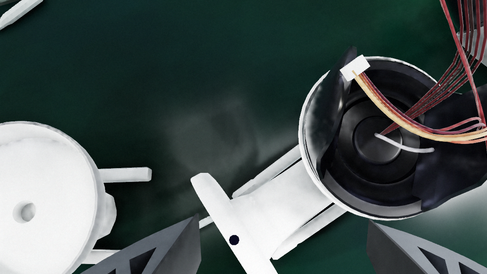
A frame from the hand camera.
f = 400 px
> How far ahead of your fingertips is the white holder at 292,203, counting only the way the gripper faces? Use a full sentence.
Looking down the gripper's axis, the fingertips are behind the white holder at 292,203 by 107 millimetres.
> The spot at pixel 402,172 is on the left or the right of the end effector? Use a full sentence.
To bring the tool in line with the spot at pixel 402,172, nudge it right.
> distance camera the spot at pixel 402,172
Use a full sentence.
The z-distance from the camera to the spot at pixel 402,172 is 218 millimetres.
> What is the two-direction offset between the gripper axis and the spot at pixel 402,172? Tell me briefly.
You'd move 67 millimetres to the right and 30 millimetres down.
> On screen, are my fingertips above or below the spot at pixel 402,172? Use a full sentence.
The fingertips appear below the spot at pixel 402,172 in the picture.
